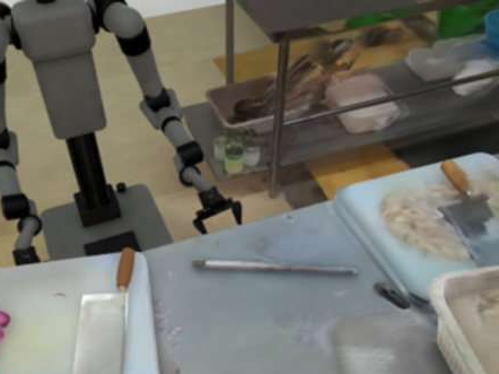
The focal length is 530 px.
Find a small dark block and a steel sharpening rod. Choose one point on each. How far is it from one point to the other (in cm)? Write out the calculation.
Small dark block: at (387, 293), depth ≈ 100.1 cm
Steel sharpening rod: at (200, 263), depth ≈ 106.1 cm
Offset across the image ≈ 36.0 cm
Depth offset = 106.1 − 100.1 = 6.0 cm
Total distance = √(offset across the image² + depth offset²) = √(36.0² + 6.0²) = 36.5 cm
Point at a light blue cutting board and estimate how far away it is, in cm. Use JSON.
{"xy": [411, 262], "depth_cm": 102.6}
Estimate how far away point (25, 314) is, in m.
0.969
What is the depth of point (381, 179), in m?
1.193
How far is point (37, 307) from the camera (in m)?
0.978
